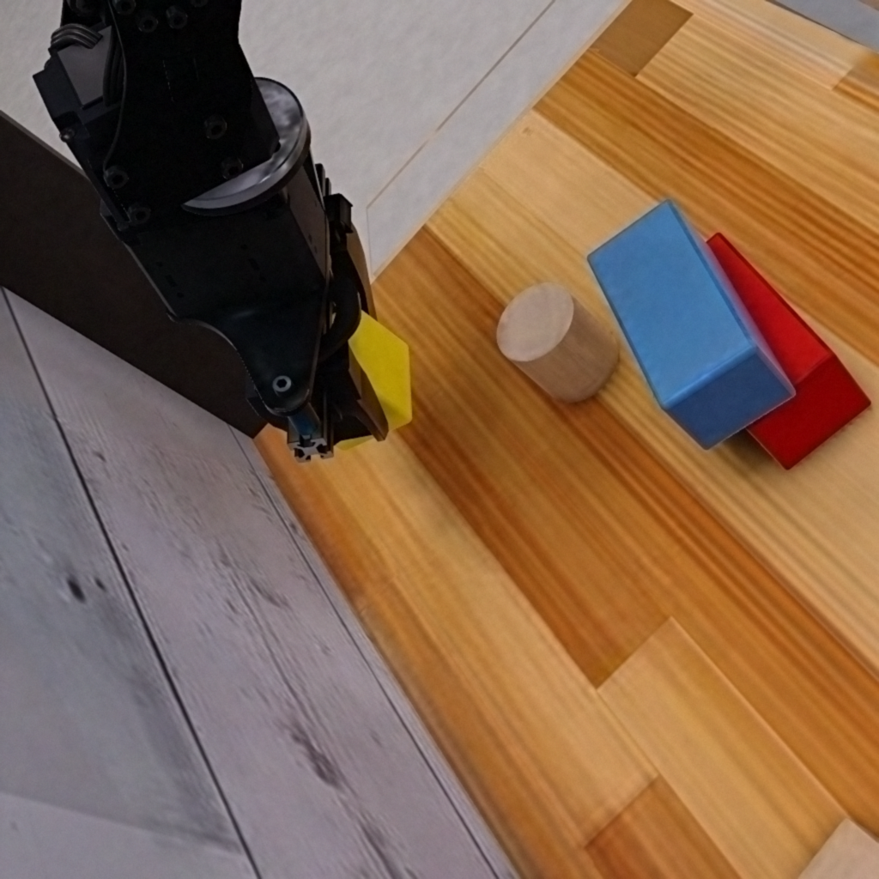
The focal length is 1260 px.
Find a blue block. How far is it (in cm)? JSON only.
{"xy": [727, 367], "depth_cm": 31.1}
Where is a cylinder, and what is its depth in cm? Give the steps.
Position in the image: (569, 363)
Opposite edges: (512, 299), (601, 388)
Size in the image = sqrt((601 - 512)^2 + (388 - 299)^2) = 126 px
True size ≈ 4.0 cm
Depth = focal length * true size / size in the image = 1260 * 4.0 / 126 = 40.0 cm
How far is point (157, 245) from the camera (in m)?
0.32
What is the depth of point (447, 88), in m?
1.42
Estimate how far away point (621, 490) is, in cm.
38.6
